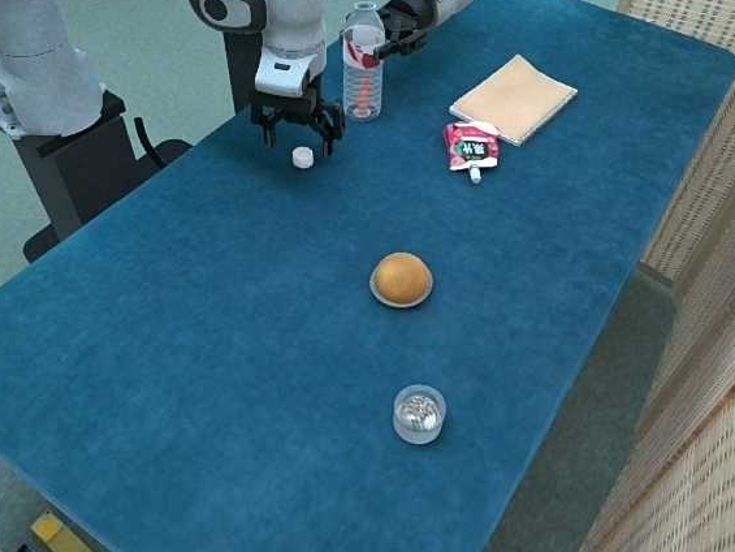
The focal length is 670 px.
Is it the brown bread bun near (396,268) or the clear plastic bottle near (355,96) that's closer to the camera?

Looks like the brown bread bun.

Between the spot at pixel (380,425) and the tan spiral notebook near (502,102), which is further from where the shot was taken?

The tan spiral notebook near (502,102).

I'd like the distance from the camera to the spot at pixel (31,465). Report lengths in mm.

I'd say 761 millimetres.

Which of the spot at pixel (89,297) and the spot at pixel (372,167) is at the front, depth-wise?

It's the spot at pixel (89,297).

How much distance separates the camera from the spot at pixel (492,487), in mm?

Its depth is about 756 millimetres.

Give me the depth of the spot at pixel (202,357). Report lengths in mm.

I'd say 856 millimetres.

